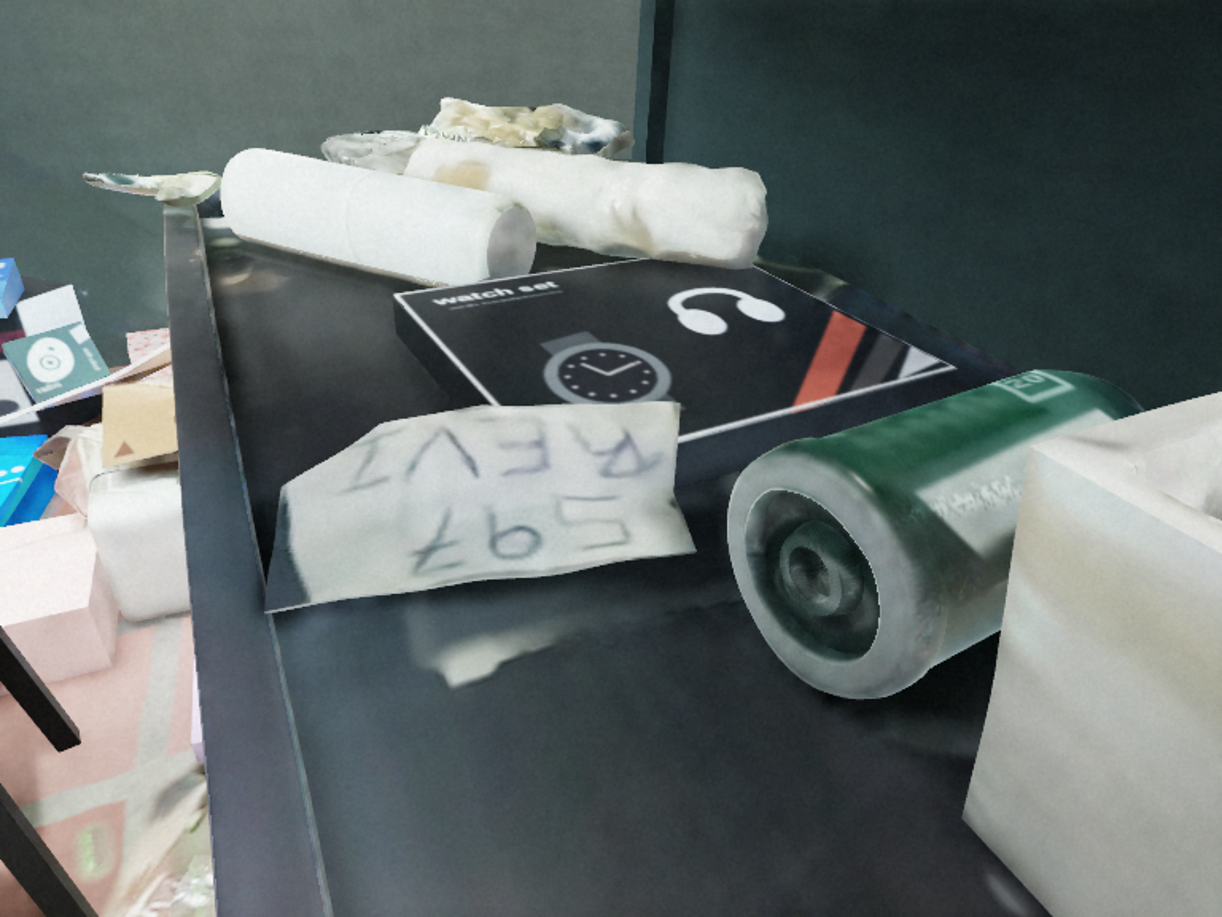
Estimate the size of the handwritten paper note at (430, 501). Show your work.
Real size ≈ 14.2 cm
Edge pixels: (277, 522), (674, 469)
Size in the image = √((674 − 277)² + (522 − 469)²) = 401 px
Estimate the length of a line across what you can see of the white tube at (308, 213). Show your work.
Real size ≈ 6.6 cm
Edge pixels: (300, 255), (319, 161)
Size in the image = √((319 − 300)² + (255 − 161)²) = 96 px
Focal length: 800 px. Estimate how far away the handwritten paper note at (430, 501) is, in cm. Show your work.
Depth = focal length × real size / size in the image = 800 × 14.2 / 401 = 28.3 cm
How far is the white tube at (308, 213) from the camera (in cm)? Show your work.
Depth = focal length × real size / size in the image = 800 × 6.6 / 96 = 55.0 cm
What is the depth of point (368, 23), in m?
1.707
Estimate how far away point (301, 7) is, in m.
1.642
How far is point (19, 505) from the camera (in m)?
1.293
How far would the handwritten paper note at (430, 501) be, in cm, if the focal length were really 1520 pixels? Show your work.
Depth = focal length × real size / size in the image = 1520 × 14.2 / 401 = 53.8 cm
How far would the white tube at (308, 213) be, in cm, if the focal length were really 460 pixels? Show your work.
Depth = focal length × real size / size in the image = 460 × 6.6 / 96 = 31.6 cm
